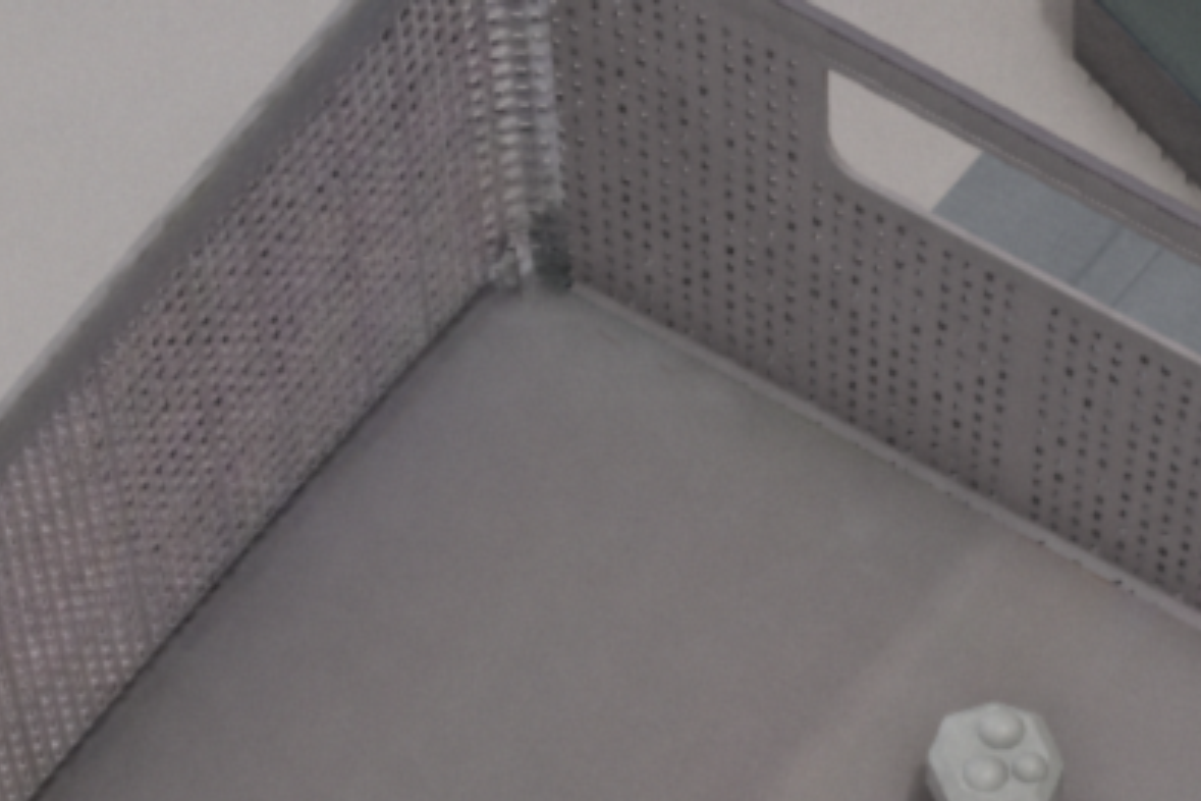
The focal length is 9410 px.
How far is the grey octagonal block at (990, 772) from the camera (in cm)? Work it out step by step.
Real size ≈ 2.9 cm
Endpoints: (929, 749), (1060, 798)
Apparent size = √((1060 - 929)² + (798 - 749)²) = 140 px
Depth = focal length · real size / apparent size = 9410 · 2.9 / 140 = 194.9 cm
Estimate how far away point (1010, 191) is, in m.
2.088
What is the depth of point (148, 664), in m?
2.003
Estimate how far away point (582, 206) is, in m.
2.040
